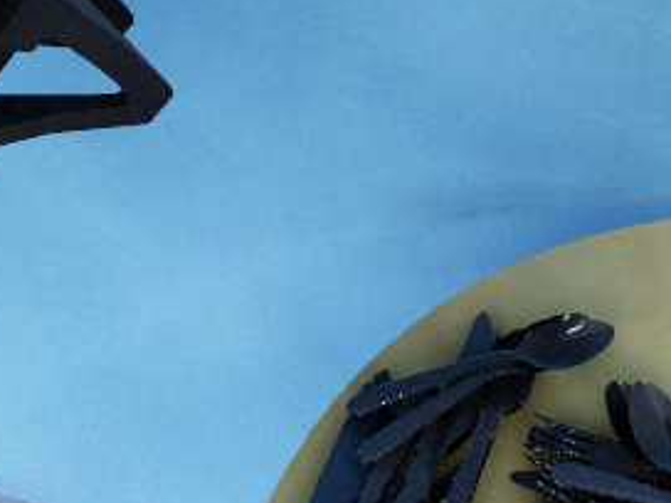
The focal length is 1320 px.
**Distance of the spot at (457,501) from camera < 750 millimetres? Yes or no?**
yes

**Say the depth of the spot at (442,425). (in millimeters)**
631 millimetres

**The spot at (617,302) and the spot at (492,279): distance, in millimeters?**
68 millimetres

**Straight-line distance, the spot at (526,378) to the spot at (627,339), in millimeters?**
70 millimetres

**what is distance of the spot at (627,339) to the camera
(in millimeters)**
682 millimetres

